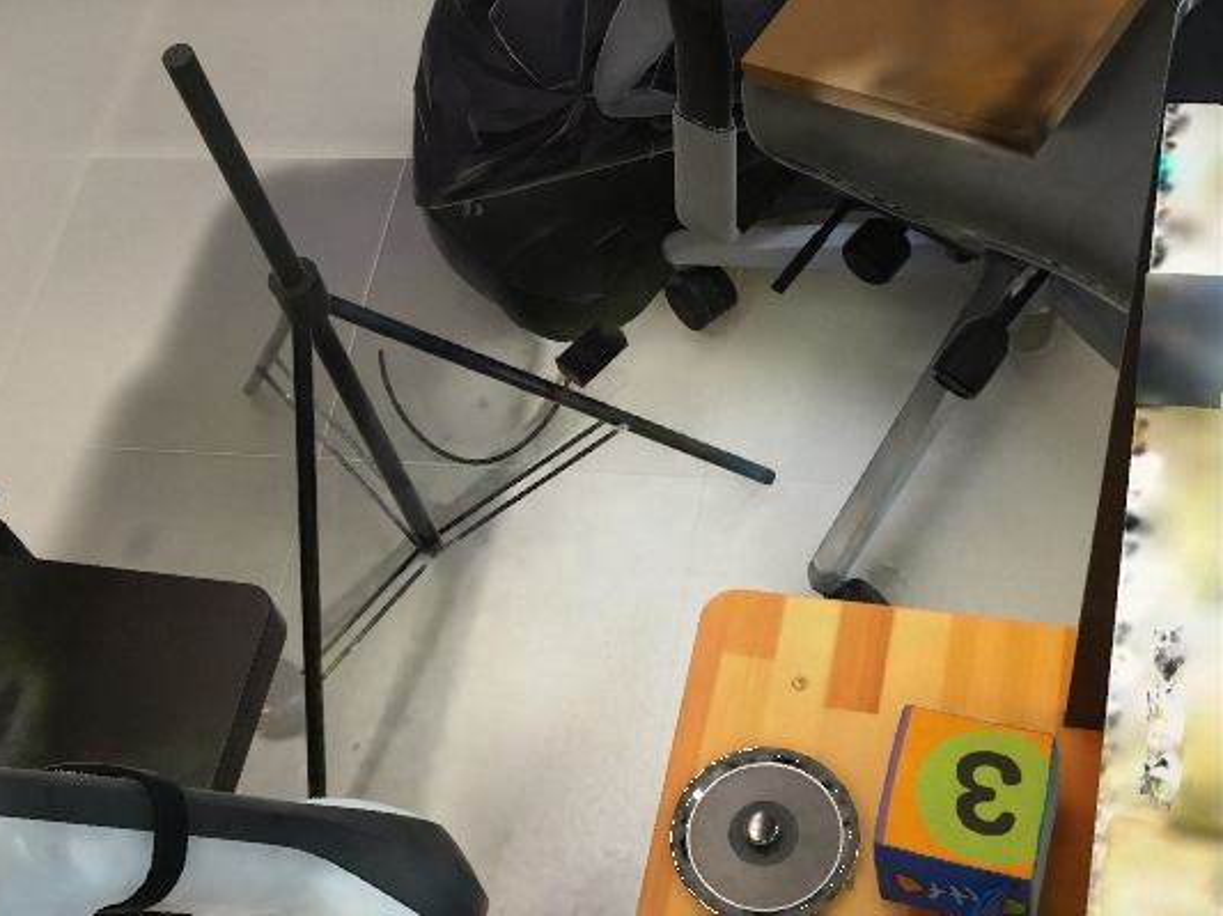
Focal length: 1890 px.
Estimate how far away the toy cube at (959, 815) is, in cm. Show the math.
Real span ≈ 8.2 cm
Edges: (881, 800), (1050, 834)
Apparent span = sqrt((1050 - 881)^2 + (834 - 800)^2) = 172 px
Distance = focal length * real span / apparent span = 1890 * 8.2 / 172 = 90.1 cm
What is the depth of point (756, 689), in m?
1.038
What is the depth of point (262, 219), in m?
1.377
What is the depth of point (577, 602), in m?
1.761
